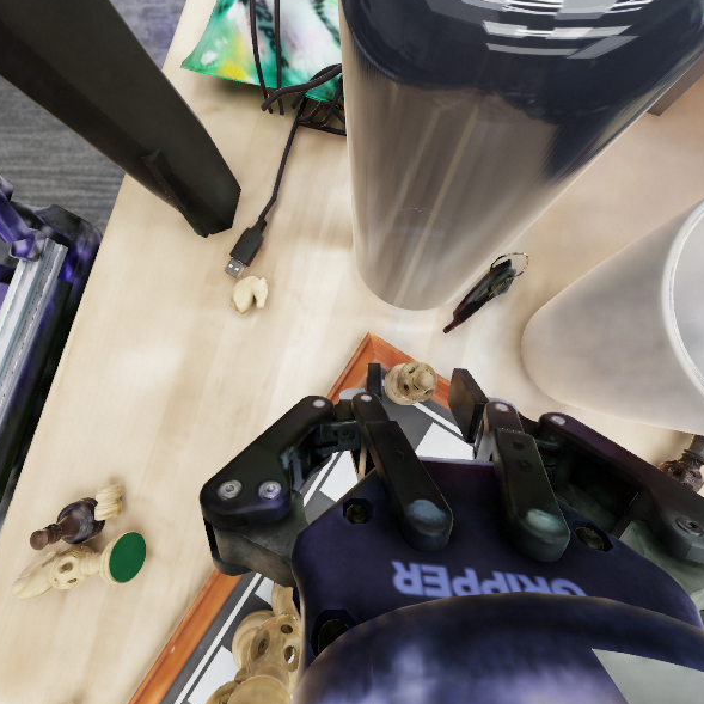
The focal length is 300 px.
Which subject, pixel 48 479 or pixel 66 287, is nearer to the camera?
pixel 48 479

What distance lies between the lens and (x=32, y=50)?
0.12 m

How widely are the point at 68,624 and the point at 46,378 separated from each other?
306mm

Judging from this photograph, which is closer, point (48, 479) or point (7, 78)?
point (7, 78)

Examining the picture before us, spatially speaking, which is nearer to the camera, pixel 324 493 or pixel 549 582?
pixel 549 582

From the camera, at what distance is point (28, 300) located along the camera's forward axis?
1.142ft

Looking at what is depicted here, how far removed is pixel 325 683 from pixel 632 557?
7.3 cm

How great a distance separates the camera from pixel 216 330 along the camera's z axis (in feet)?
0.78

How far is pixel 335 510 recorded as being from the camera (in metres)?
0.07

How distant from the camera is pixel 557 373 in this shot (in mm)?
179

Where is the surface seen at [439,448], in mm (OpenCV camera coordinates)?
(57, 66, 198)

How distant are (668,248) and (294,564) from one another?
160 mm

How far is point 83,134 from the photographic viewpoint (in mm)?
163

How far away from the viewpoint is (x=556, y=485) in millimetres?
112

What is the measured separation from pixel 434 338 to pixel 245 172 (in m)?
0.20

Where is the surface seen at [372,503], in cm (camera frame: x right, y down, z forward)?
(0.5, 4.0, 7.5)

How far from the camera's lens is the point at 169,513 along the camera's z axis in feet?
0.71
